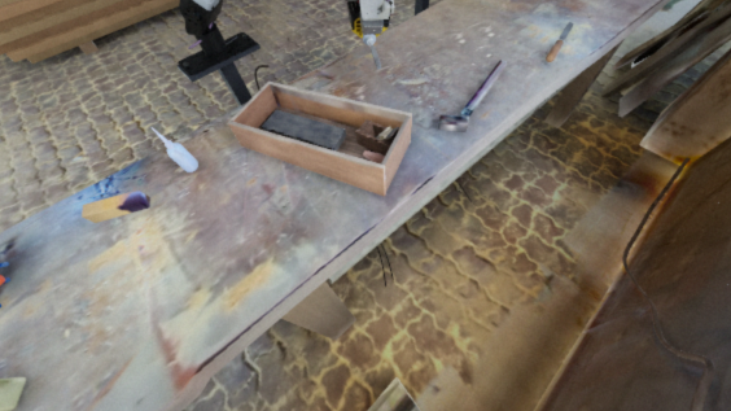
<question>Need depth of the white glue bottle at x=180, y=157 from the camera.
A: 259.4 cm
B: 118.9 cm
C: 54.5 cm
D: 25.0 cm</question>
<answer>C</answer>
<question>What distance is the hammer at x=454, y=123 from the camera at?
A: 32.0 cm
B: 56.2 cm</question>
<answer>B</answer>
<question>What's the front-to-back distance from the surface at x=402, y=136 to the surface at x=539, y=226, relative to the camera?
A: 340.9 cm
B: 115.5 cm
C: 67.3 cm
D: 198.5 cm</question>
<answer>C</answer>
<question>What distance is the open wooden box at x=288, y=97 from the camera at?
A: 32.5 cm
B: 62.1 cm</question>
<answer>B</answer>
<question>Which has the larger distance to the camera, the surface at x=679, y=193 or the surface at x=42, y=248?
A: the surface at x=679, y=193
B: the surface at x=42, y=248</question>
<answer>A</answer>
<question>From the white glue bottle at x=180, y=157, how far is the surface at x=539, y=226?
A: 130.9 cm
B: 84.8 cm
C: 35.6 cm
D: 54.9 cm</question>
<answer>A</answer>
